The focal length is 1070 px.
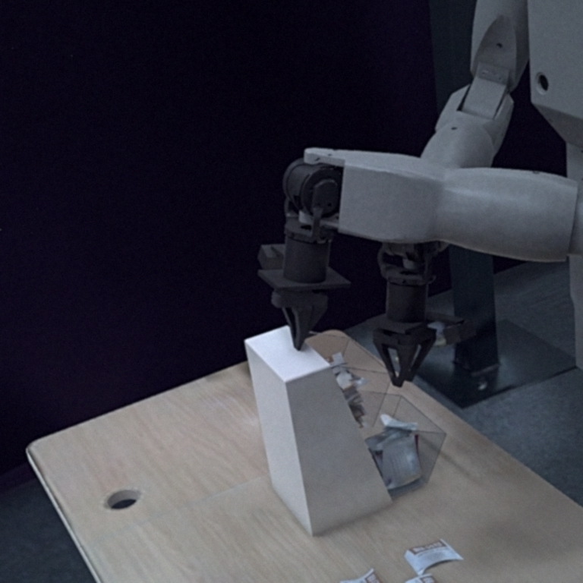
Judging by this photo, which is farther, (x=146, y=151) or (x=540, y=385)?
(x=540, y=385)

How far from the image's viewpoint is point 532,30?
1.498 meters

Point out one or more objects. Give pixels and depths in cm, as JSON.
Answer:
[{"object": "white organizer", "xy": [323, 434], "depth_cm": 139.8}, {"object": "sachet", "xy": [423, 559], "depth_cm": 137.3}]

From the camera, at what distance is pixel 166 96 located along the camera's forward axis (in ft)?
8.877

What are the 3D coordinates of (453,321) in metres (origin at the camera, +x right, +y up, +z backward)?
(0.223, -0.041, -1.473)

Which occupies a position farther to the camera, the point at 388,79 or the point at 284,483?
the point at 388,79

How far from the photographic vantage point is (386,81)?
305.2cm

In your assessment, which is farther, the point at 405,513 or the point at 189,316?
the point at 189,316

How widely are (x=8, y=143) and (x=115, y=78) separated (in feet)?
0.995

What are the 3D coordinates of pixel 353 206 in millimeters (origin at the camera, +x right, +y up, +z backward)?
(75, 103, -1296)

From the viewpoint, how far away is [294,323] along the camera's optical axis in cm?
140.8

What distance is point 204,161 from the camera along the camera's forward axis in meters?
2.817

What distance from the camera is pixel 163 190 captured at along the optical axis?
2.774m

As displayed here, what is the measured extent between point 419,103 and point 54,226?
1.129 m

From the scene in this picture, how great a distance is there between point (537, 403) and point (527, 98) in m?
0.969

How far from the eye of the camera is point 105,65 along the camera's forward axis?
2.585 meters

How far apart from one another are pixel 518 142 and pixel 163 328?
1.266 m

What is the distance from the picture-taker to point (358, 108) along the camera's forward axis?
9.938 feet
